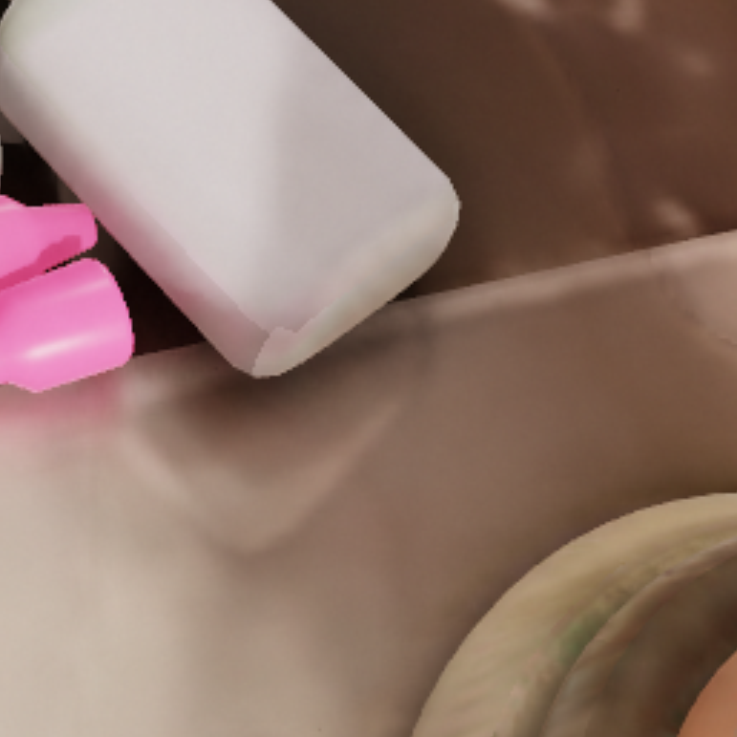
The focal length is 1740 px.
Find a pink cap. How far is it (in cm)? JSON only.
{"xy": [90, 334], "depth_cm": 22.2}
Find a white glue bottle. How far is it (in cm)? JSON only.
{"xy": [167, 156], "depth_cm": 23.2}
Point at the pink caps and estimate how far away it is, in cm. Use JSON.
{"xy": [7, 253], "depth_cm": 22.6}
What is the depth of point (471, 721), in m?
0.208
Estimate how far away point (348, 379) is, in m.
0.241
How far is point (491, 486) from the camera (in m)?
0.237
